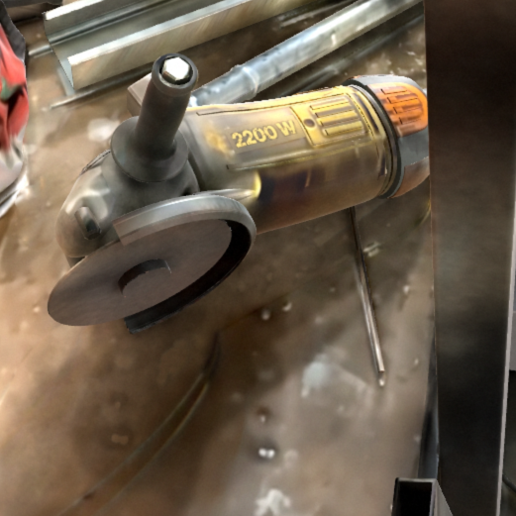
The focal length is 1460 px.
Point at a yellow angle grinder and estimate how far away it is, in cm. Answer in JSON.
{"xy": [175, 222], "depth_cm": 106.1}
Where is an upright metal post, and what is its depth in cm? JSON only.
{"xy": [468, 51], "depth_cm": 72.6}
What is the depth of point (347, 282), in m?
1.257
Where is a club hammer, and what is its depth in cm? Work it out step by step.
Location: (370, 11)
Endpoints: (302, 31), (317, 59)
Span in the image = sqrt((317 - 302)^2 + (59 - 31)^2) = 32 px
Actual span ≈ 3.0 cm
Distance = focal length * actual span / span in the image = 1460 * 3.0 / 32 = 136.9 cm
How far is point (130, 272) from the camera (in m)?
1.116
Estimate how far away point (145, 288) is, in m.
1.141
